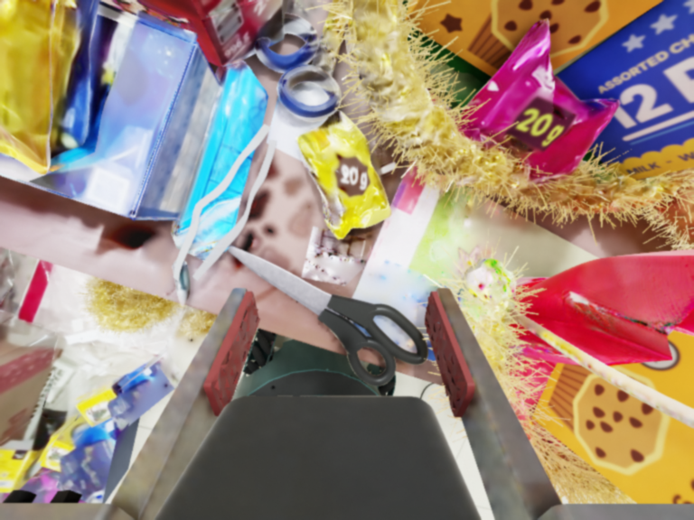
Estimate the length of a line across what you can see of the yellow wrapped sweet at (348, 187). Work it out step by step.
Physical size ≈ 8.6 cm
Opposite edges: (324, 121), (364, 228)
Apparent size = √((364 - 324)² + (228 - 121)²) = 114 px
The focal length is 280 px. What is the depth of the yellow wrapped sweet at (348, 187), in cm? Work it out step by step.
Distance from the camera = focal length × physical size / apparent size = 280 × 8.6 / 114 = 21.1 cm
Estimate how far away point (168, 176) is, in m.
0.161
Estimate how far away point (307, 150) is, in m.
0.203
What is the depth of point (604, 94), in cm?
16.1
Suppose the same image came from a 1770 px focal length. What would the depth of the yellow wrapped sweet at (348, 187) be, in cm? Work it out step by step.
Distance from the camera = focal length × physical size / apparent size = 1770 × 8.6 / 114 = 133.5 cm
